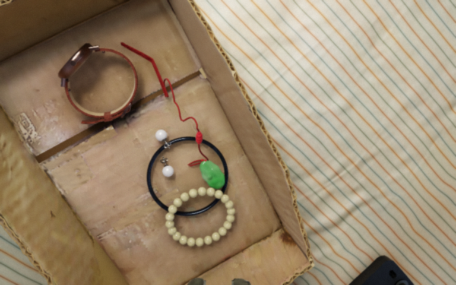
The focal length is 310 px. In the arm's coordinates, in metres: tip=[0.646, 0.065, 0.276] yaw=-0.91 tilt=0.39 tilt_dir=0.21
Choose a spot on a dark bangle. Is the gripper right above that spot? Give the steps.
Dark bangle: at (149, 176)
Where the gripper would land: (188, 165)
Error right in the image ≈ -0.033 m
Error up in the image ≈ -0.006 m
Image right, in the arm's axes = (cos(yaw), sin(yaw)) = (cos(-0.91), sin(-0.91)) = (0.614, -0.790)
Image up, in the arm's axes = (-sin(yaw), cos(yaw)) = (0.790, 0.614)
Move = error right · image right + error up · image up = -0.033 · (0.614, -0.790) + (-0.006) · (0.790, 0.614) = (-0.025, 0.022) m
Target = tip + move = (0.646, 0.065) + (-0.025, 0.022) = (0.621, 0.087) m
Length of the move = √((-0.025)² + 0.022²) = 0.033 m
Lined up (within 0.02 m)? 0.033 ≥ 0.02, so no
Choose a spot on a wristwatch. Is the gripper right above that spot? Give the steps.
Wristwatch: at (77, 59)
Where the gripper would land: (188, 165)
Error right in the image ≈ -0.077 m
Error up in the image ≈ 0.083 m
Image right, in the arm's axes = (cos(yaw), sin(yaw)) = (cos(-0.91), sin(-0.91)) = (0.614, -0.790)
Image up, in the arm's axes = (-sin(yaw), cos(yaw)) = (0.790, 0.614)
Move = error right · image right + error up · image up = -0.077 · (0.614, -0.790) + 0.083 · (0.790, 0.614) = (0.018, 0.112) m
Target = tip + move = (0.646, 0.065) + (0.018, 0.112) = (0.664, 0.177) m
Length of the move = √(0.018² + 0.112²) = 0.113 m
Lined up (within 0.02 m)? 0.113 ≥ 0.02, so no
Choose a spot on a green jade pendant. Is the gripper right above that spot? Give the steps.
Green jade pendant: at (213, 177)
Where the gripper would land: (188, 165)
Error right in the image ≈ 0.021 m
Error up in the image ≈ -0.009 m
Image right, in the arm's axes = (cos(yaw), sin(yaw)) = (cos(-0.91), sin(-0.91)) = (0.614, -0.790)
Image up, in the arm's axes = (-sin(yaw), cos(yaw)) = (0.790, 0.614)
Move = error right · image right + error up · image up = 0.021 · (0.614, -0.790) + (-0.009) · (0.790, 0.614) = (0.006, -0.022) m
Target = tip + move = (0.646, 0.065) + (0.006, -0.022) = (0.652, 0.043) m
Length of the move = √(0.006² + (-0.022)²) = 0.023 m
Lined up (within 0.02 m)? 0.023 ≥ 0.02, so no
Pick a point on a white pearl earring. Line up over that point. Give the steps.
White pearl earring: at (168, 171)
Where the gripper would land: (188, 165)
Error right in the image ≈ -0.017 m
Error up in the image ≈ -0.002 m
Image right, in the arm's axes = (cos(yaw), sin(yaw)) = (cos(-0.91), sin(-0.91)) = (0.614, -0.790)
Image up, in the arm's axes = (-sin(yaw), cos(yaw)) = (0.790, 0.614)
Move = error right · image right + error up · image up = -0.017 · (0.614, -0.790) + (-0.002) · (0.790, 0.614) = (-0.012, 0.012) m
Target = tip + move = (0.646, 0.065) + (-0.012, 0.012) = (0.634, 0.077) m
Length of the move = √((-0.012)² + 0.012²) = 0.017 m
Lined up before moving (within 0.02 m)? 0.017 < 0.02, so yes
